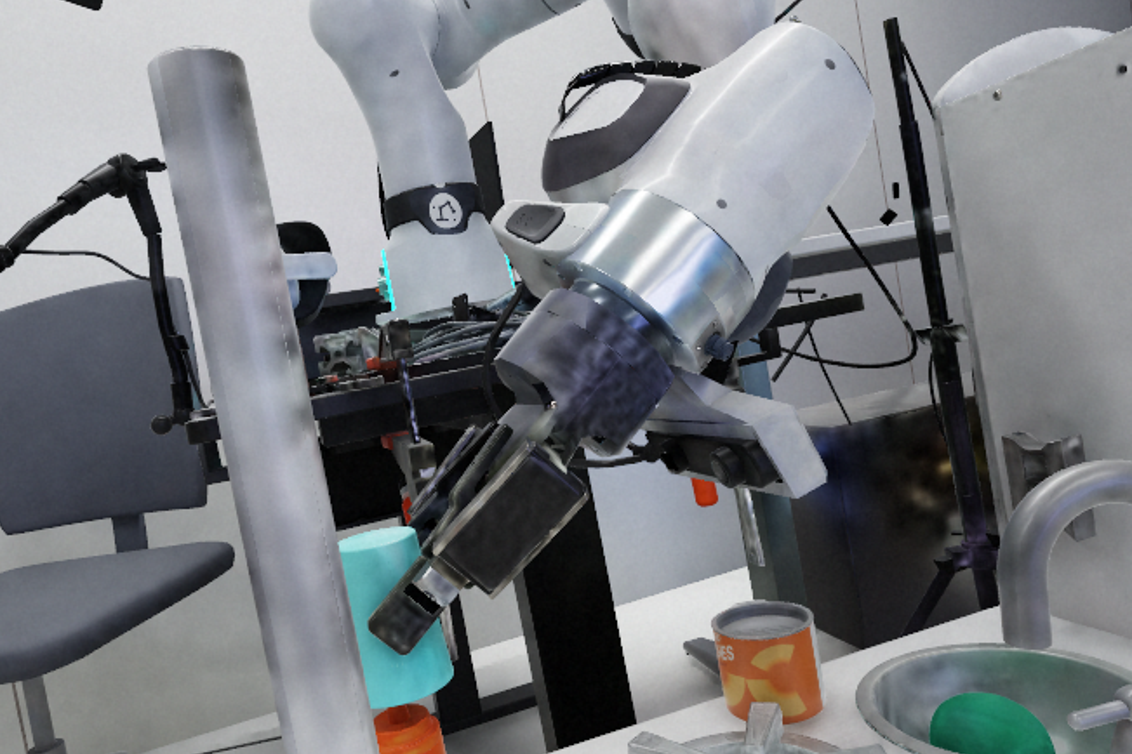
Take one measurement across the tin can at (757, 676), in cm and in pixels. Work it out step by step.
Actual size ≈ 6.3 cm
Opposite edges: (721, 682), (820, 666)
Size in pixels = √((820 - 721)² + (682 - 666)²) = 100 px
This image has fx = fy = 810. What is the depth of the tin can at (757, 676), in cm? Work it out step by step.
Distance from the camera = focal length × actual size / size in pixels = 810 × 6.3 / 100 = 51.0 cm
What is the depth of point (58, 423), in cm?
145.0
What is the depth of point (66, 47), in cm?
168.6
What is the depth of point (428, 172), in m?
0.916
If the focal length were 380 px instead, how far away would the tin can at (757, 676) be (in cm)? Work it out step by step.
Distance from the camera = focal length × actual size / size in pixels = 380 × 6.3 / 100 = 23.9 cm
